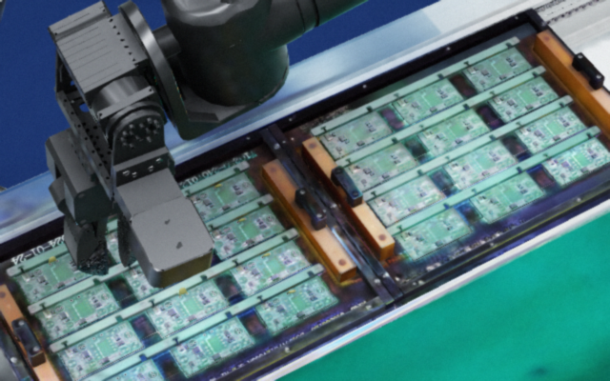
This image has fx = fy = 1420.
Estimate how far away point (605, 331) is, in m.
1.263
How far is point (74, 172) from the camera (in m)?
1.008
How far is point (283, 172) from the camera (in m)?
1.338
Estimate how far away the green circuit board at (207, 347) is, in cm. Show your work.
Actual size ≈ 6.6 cm
Edges: (178, 363), (244, 329)
Apparent size = √((244 - 178)² + (363 - 329)²) = 74 px
Depth = focal length · actual size / apparent size = 1420 · 6.6 / 74 = 126.6 cm
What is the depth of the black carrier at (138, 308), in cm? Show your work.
Actual size ≈ 31.8 cm
Edges: (9, 366), (335, 220)
Apparent size = √((335 - 9)² + (366 - 220)²) = 357 px
Depth = focal length · actual size / apparent size = 1420 · 31.8 / 357 = 126.5 cm
